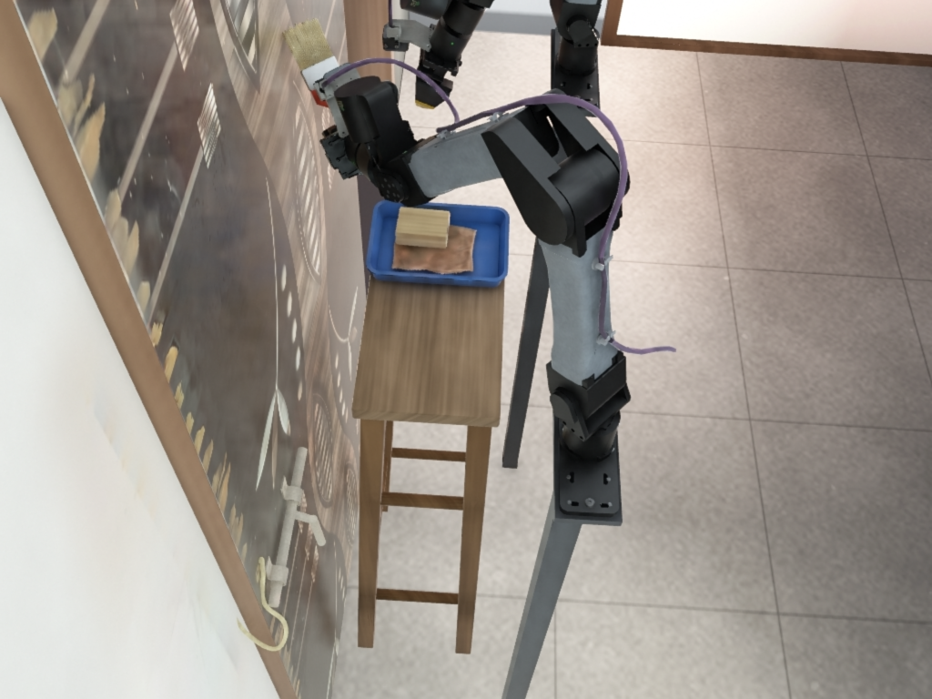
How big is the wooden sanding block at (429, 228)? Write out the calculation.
Real span ≈ 8.9 cm
Opposite edges: (396, 225), (448, 230)
Span in pixels = sqrt((448 - 396)^2 + (230 - 225)^2) = 52 px
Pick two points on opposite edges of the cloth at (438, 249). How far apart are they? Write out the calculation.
Real span ≈ 13.5 cm
Opposite edges: (394, 245), (472, 252)
Span in pixels = sqrt((472 - 394)^2 + (252 - 245)^2) = 78 px
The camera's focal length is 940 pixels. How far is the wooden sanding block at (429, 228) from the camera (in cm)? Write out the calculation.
Distance from the camera = focal length * real span / span in pixels = 940 * 8.9 / 52 = 160.9 cm
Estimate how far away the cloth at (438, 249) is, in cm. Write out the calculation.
Distance from the camera = focal length * real span / span in pixels = 940 * 13.5 / 78 = 162.7 cm
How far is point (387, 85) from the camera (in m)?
1.06
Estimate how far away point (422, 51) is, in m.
1.50
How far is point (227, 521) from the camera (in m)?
1.13
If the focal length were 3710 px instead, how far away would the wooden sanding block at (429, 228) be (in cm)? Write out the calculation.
Distance from the camera = focal length * real span / span in pixels = 3710 * 8.9 / 52 = 635.0 cm
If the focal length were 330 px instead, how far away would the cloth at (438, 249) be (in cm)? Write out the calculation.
Distance from the camera = focal length * real span / span in pixels = 330 * 13.5 / 78 = 57.1 cm
